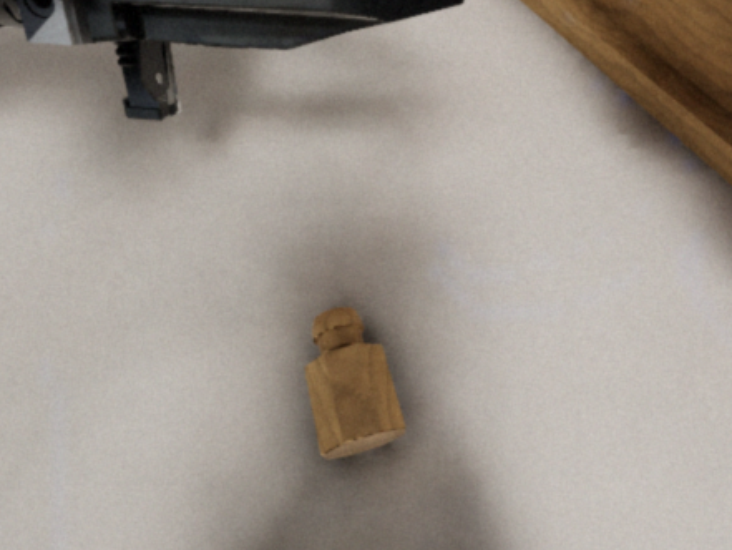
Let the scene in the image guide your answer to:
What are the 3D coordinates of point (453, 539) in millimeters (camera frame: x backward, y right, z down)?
(-115, 22, 64)

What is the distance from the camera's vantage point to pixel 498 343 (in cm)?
13.6

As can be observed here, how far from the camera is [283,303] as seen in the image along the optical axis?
0.147m

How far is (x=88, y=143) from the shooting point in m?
0.185

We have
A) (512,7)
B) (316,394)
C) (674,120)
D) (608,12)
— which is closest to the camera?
(316,394)

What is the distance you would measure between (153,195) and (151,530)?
108mm

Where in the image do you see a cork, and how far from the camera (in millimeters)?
(367,389), 111 millimeters

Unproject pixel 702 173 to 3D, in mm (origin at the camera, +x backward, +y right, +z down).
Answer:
(-160, 129, -39)

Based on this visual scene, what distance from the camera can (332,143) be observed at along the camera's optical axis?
17.8 centimetres

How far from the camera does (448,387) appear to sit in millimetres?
131

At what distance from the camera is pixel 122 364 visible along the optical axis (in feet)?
0.464

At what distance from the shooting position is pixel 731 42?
14.6 centimetres

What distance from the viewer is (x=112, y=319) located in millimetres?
148

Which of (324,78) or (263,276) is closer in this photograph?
(263,276)

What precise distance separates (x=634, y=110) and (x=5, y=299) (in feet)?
0.793

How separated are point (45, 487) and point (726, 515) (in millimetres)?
173

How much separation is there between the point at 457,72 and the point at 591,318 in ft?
0.404

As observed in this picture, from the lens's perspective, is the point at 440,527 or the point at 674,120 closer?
the point at 440,527
